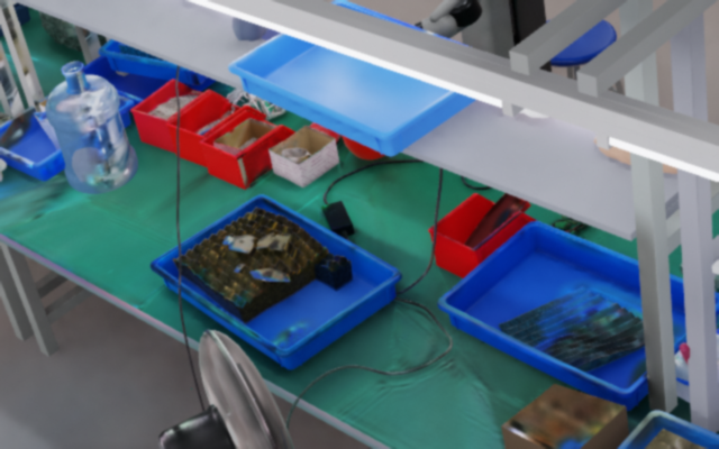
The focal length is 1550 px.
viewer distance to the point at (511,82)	262 cm.
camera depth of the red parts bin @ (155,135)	455 cm.
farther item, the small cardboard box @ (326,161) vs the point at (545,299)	The small cardboard box @ (326,161).
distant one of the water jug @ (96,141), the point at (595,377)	The water jug @ (96,141).
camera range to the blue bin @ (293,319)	383 cm.
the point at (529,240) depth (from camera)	386 cm.
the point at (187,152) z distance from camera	447 cm.
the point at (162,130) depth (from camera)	451 cm.
